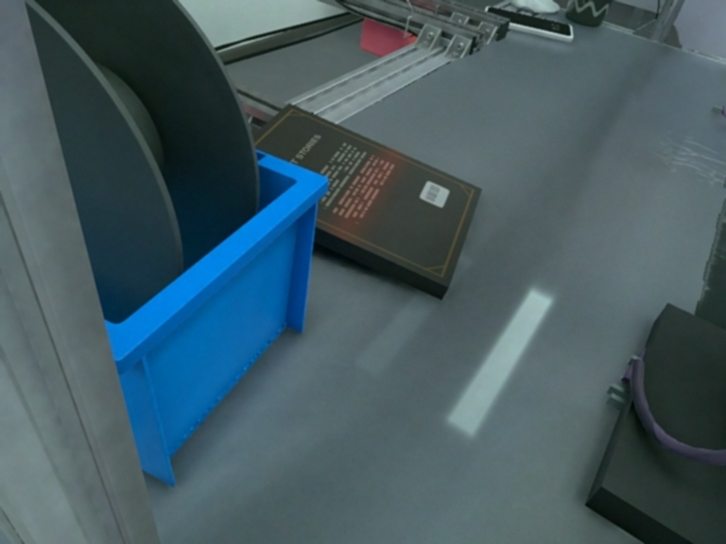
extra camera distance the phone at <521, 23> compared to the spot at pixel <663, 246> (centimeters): 43.6
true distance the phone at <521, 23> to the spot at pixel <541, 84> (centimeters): 24.0
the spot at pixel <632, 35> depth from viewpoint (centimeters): 102.9
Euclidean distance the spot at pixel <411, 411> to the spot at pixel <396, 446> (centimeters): 2.6
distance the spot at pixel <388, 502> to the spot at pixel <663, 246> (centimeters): 36.5
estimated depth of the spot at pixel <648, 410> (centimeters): 31.1
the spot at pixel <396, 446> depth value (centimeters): 30.6
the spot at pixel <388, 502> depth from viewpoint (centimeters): 28.1
